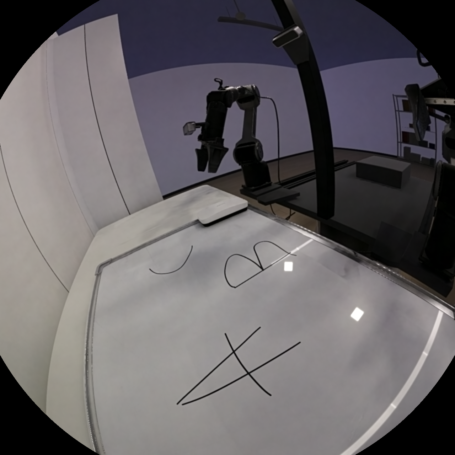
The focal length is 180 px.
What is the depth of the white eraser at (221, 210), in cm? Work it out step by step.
True size ≈ 13.1 cm
Opposite edges: (199, 220), (246, 200)
Apparent size = sqrt((246 - 199)^2 + (220 - 200)^2) = 51 px
Distance from the camera = focal length * true size / apparent size = 180 * 13.1 / 51 = 46.2 cm
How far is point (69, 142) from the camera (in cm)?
52.4
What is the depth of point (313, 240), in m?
0.290
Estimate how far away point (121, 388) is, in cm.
12.2
